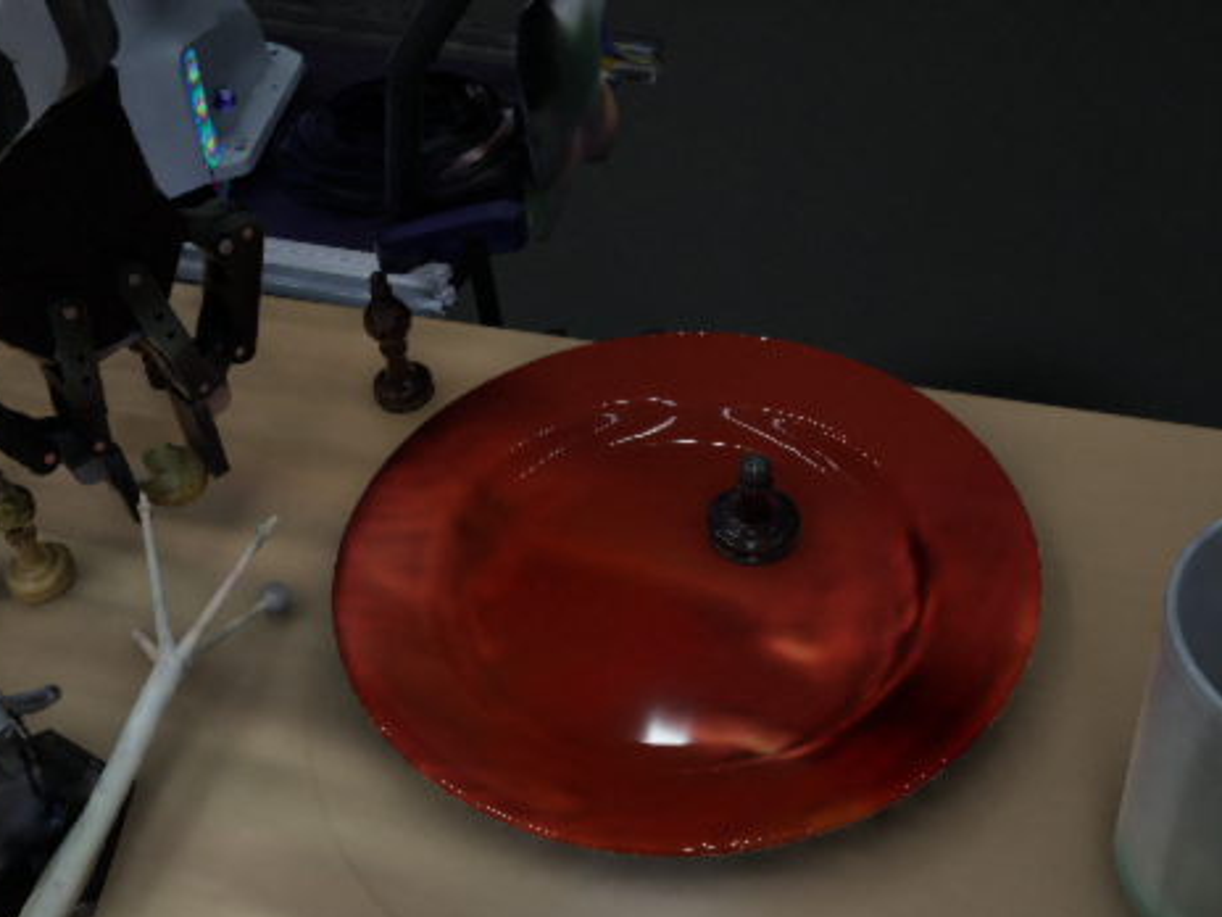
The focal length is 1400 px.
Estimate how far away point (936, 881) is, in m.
0.437
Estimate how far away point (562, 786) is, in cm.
45.7
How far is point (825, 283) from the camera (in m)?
2.190
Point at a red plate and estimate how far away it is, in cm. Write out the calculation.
Location: (857, 675)
Edge pixels: (332, 594), (1042, 594)
Size in the image = 1042 - 332 = 710 px
Real size ≈ 25.4 cm
Depth = focal length * real size / size in the image = 1400 * 25.4 / 710 = 50.1 cm
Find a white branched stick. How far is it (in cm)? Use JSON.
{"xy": [40, 913], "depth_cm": 43.7}
